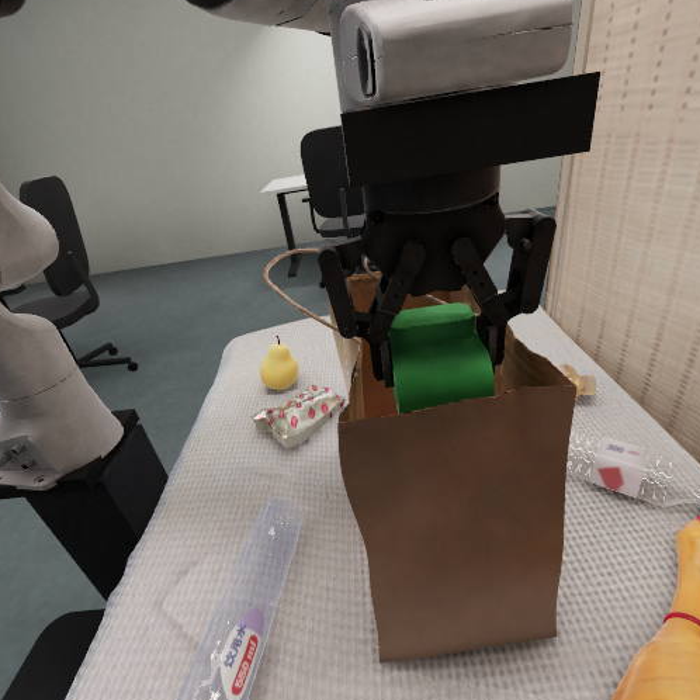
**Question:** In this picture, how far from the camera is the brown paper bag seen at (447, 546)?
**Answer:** 31.0 cm

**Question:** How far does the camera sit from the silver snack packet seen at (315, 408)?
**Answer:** 67.8 cm

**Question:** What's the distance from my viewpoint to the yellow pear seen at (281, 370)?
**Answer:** 75.8 cm

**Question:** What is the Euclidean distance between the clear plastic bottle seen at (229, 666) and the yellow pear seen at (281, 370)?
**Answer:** 47.4 cm

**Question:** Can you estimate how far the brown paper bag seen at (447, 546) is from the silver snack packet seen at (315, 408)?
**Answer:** 39.4 cm

